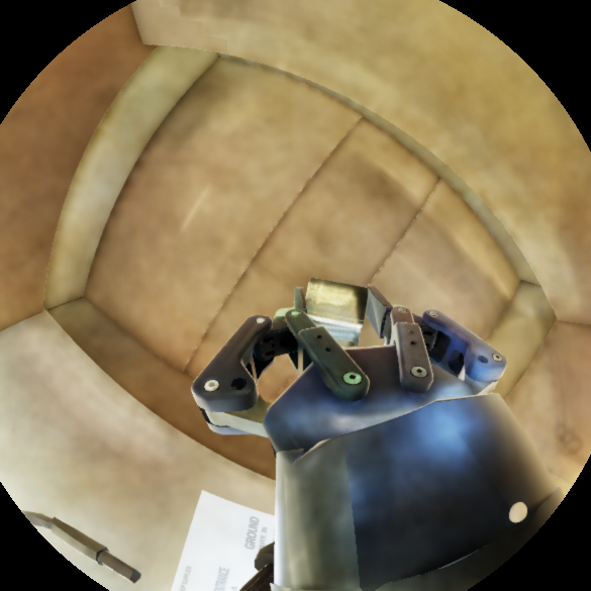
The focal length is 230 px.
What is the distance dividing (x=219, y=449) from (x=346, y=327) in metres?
0.165

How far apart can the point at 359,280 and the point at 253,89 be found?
8.66 inches

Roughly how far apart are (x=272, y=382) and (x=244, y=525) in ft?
0.495

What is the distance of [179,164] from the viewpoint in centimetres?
18.5

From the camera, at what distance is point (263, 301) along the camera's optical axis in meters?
0.218

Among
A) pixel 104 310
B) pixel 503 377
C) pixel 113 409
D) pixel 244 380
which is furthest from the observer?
pixel 104 310

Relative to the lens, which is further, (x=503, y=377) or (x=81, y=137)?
(x=503, y=377)

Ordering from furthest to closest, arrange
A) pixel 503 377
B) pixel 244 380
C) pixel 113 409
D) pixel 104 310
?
pixel 104 310, pixel 503 377, pixel 113 409, pixel 244 380

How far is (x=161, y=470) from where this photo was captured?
4.78 inches

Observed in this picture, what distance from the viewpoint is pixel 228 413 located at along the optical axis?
7.1 centimetres

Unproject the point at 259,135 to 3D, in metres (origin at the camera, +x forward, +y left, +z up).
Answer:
(0.179, 0.032, 0.148)

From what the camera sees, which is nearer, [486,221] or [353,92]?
[353,92]

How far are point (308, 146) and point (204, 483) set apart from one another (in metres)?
0.300

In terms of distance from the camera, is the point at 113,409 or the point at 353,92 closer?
the point at 353,92

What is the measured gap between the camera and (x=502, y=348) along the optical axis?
0.616 feet

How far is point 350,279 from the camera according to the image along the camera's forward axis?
21.1 cm

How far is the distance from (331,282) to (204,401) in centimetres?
11.8

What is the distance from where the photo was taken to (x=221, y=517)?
0.113 meters

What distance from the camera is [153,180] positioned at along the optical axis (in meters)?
0.189

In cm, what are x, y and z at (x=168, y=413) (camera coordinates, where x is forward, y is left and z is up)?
(17.9, 12.1, -11.2)

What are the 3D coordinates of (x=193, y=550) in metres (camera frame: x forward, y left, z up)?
(0.078, 0.068, -0.173)

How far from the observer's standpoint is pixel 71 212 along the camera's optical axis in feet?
0.450

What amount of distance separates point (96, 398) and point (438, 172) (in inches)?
14.79
